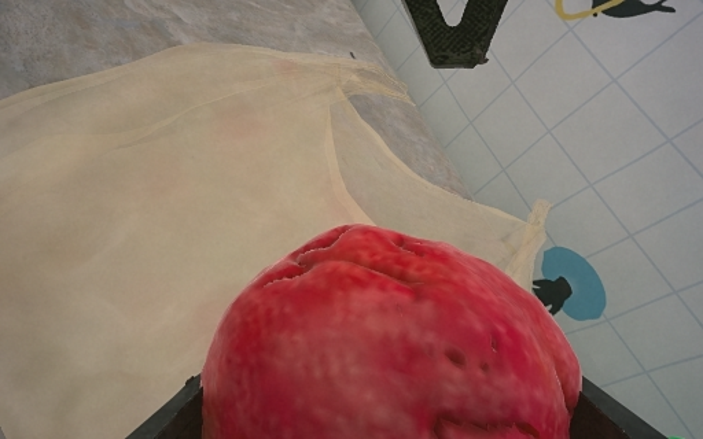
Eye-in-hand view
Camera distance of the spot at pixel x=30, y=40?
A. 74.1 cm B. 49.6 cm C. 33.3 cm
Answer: C
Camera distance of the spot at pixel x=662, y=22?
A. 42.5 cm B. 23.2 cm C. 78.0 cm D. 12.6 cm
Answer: A
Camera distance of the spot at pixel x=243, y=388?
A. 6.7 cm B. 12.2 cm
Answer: A
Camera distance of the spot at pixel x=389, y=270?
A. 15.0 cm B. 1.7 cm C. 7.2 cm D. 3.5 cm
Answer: C
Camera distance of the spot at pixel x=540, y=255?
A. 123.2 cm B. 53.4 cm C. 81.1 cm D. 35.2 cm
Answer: B
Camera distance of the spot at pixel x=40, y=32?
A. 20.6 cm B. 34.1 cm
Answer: B
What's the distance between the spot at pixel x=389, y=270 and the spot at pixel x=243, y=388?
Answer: 2.9 cm.
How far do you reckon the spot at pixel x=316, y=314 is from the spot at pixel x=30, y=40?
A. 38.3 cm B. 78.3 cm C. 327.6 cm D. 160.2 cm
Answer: A
